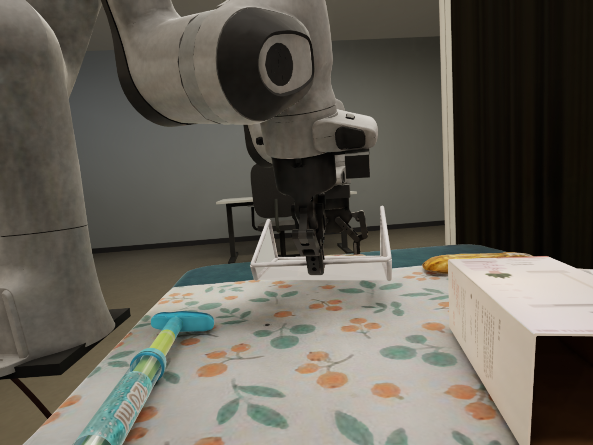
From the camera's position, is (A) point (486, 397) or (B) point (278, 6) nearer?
(A) point (486, 397)

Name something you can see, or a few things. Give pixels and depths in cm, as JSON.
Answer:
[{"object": "white mesh basket", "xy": [370, 269], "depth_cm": 49.6}]

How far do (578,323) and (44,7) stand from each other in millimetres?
610

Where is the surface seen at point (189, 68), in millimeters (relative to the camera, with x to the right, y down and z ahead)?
(-86, -124, 296)

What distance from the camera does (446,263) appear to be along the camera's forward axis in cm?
64.2

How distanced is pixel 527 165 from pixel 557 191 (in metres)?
0.103

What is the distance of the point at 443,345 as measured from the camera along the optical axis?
15.36 inches

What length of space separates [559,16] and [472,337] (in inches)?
40.73

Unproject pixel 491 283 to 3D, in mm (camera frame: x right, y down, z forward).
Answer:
(165, 52, 312)

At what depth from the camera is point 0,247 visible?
40.1 cm

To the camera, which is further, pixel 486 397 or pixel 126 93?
pixel 126 93

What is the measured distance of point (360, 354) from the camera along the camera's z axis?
0.383m

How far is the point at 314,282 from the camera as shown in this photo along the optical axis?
664 millimetres

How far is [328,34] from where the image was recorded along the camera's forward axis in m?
0.367

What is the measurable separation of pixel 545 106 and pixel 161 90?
1.061 metres

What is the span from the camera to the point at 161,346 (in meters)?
0.377

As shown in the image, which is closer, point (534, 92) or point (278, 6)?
point (278, 6)

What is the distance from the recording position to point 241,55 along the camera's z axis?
279 mm
